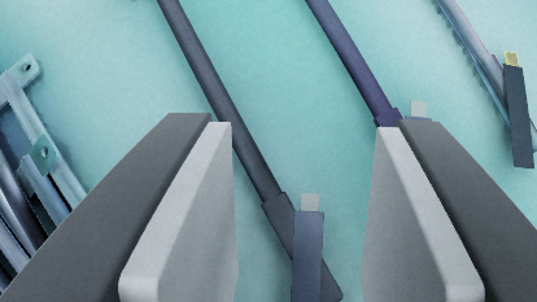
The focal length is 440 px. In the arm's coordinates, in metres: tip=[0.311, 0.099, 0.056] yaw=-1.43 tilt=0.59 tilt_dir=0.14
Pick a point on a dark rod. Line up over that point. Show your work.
Dark rod: pixel (266, 182)
Going straight down, the gripper lands at: (300, 213)
Gap right in the image ≈ -0.007 m
Gap up in the image ≈ 0.006 m
Image right, in the arm's axes = (cos(yaw), sin(yaw)) = (cos(-1.43), sin(-1.43)) = (0.140, -0.990)
Image up, in the arm's axes = (-sin(yaw), cos(yaw)) = (0.990, 0.140)
Move = gap right × image right + gap up × image up = -0.007 × (0.140, -0.990) + 0.006 × (0.990, 0.140) = (0.005, 0.008) m
New position = tip + move = (0.311, 0.099) + (0.005, 0.008) = (0.316, 0.107) m
Distance to move = √(0.005² + 0.008²) = 0.009 m
Lined up to begin with (within 0.02 m)? 0.009 < 0.02, so yes
